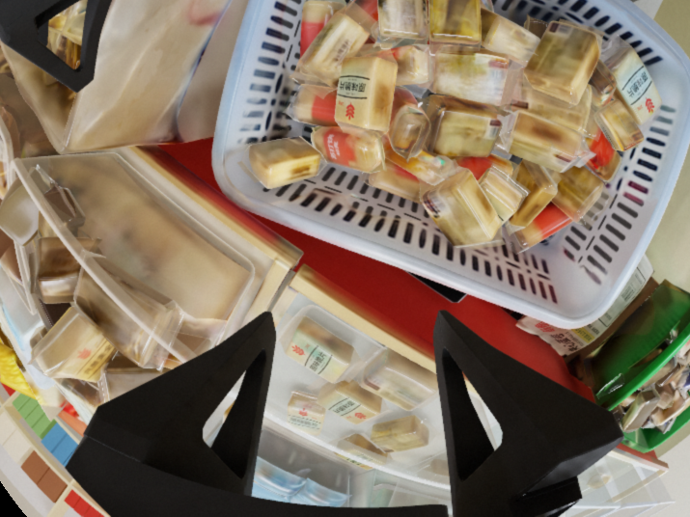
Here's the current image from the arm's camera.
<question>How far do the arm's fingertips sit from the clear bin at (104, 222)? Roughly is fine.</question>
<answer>~23 cm</answer>
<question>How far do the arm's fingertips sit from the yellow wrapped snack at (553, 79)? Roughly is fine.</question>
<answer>~24 cm</answer>
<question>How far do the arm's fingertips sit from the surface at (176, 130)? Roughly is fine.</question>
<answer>~30 cm</answer>
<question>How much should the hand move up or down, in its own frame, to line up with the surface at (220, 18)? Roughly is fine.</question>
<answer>17 cm up</answer>
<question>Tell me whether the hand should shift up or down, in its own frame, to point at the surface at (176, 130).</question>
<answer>up</answer>
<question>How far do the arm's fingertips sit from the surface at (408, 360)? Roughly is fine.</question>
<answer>~21 cm</answer>
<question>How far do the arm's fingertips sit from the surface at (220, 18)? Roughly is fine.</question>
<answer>~29 cm</answer>
